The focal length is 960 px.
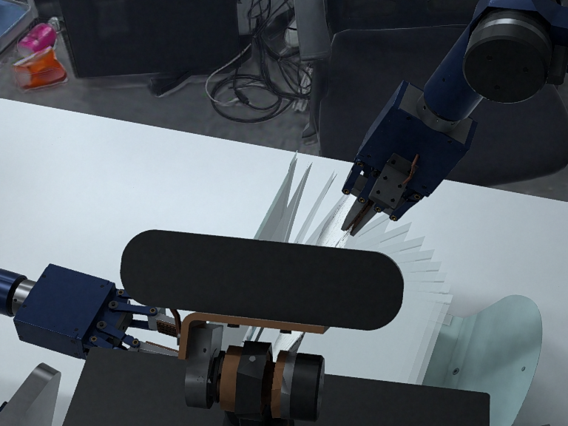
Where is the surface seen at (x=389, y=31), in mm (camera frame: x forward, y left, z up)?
(2221, -244, 420)

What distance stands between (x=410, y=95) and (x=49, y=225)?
77.4 cm

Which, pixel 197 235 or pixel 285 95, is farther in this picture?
pixel 285 95

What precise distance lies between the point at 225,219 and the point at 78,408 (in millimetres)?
825

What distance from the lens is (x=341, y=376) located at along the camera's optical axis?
678 millimetres

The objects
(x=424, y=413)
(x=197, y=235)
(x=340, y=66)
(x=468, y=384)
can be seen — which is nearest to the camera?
(x=197, y=235)

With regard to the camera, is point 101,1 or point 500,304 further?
point 101,1

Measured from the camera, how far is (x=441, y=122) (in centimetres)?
86.3

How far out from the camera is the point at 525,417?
1226mm

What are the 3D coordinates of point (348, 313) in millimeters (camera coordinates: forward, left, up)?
(513, -35, -54)

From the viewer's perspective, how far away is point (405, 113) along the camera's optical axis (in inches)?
34.28

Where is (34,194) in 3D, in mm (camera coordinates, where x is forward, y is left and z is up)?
(1530, 397, 30)

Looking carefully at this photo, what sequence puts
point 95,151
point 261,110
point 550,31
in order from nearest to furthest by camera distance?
point 550,31, point 95,151, point 261,110

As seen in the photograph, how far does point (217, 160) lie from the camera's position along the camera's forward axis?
1572mm

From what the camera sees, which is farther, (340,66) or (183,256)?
(340,66)

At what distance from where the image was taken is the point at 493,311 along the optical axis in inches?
50.15

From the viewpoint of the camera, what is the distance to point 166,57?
282.3 cm

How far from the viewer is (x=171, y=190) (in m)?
1.527

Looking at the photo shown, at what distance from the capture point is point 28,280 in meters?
1.056

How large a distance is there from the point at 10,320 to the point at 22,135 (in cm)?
39.6

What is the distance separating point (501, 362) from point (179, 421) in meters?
0.601

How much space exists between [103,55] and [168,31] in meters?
0.210

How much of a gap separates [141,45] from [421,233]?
61.48 inches
